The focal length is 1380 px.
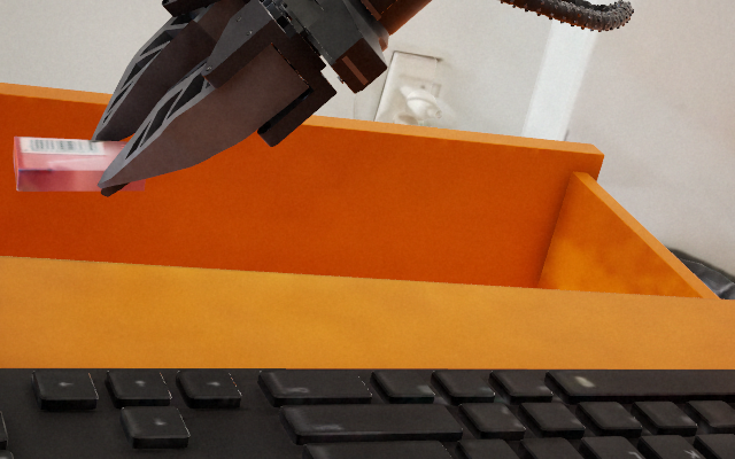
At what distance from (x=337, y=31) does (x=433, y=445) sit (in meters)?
0.170

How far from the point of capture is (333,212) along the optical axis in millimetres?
709

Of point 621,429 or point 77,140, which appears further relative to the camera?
point 77,140

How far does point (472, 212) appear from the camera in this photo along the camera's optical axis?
0.734 metres

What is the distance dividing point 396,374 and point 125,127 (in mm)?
203

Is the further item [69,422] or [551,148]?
[551,148]

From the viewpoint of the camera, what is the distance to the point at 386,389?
37.8cm

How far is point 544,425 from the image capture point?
0.377m

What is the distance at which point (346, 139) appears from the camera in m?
0.692

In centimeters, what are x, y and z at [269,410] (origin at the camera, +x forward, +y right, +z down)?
(36.1, -2.6, 4.7)

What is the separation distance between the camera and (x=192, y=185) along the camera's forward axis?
0.678m

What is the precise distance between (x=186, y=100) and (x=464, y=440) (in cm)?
19.9

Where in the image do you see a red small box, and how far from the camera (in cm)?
(37, 162), 51.5 cm

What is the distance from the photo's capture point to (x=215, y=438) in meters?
0.342

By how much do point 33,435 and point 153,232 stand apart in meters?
0.360

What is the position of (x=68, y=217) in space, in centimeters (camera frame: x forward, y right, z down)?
(66.6, -14.5, -0.6)

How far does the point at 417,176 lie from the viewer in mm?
714

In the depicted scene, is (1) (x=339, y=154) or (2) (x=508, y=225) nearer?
(1) (x=339, y=154)
